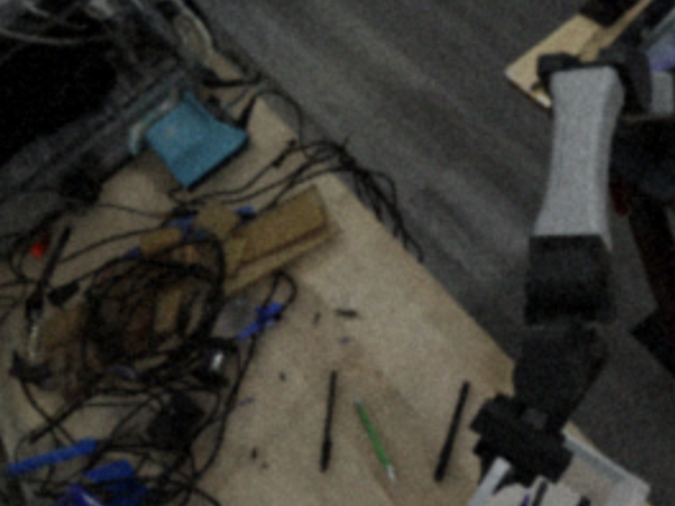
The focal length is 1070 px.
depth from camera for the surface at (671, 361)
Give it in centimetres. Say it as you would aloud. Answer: two hundred twenty centimetres
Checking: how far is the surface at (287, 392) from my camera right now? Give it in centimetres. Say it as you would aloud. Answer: one hundred forty-seven centimetres
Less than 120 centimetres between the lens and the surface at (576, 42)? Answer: no
